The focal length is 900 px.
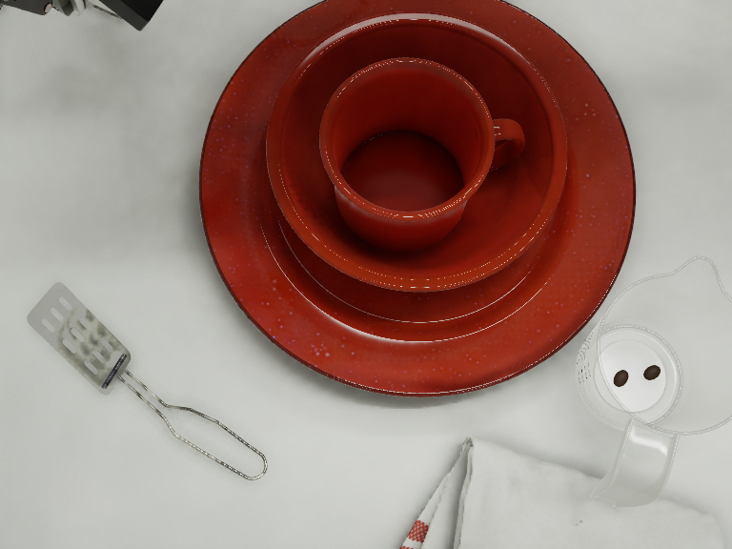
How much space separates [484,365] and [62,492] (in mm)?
255

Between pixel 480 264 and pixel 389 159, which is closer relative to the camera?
pixel 480 264

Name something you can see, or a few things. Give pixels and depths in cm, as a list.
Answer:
- clear measuring pitcher [701, 316]: 49.6 cm
- red mug [431, 168]: 54.8 cm
- small metal utensil [105, 376]: 53.4 cm

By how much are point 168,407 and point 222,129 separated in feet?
0.555

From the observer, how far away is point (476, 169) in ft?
1.535

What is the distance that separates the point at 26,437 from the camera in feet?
1.733

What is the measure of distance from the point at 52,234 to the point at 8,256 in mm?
30

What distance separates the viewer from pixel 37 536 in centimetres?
51.4

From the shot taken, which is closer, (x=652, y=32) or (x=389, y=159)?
(x=389, y=159)

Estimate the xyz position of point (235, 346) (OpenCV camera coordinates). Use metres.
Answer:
(-0.079, 0.043, 0.542)

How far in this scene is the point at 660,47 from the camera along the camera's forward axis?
1.943 ft

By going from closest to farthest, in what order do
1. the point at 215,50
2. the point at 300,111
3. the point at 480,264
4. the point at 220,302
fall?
the point at 480,264
the point at 300,111
the point at 220,302
the point at 215,50

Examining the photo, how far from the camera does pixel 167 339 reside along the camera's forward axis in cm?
54.3

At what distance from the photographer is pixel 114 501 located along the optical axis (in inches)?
20.43

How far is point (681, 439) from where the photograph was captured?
20.80 inches

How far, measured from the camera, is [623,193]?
21.11 inches

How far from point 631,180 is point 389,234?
0.154m

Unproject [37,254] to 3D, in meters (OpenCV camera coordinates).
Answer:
(-0.203, -0.012, 0.556)
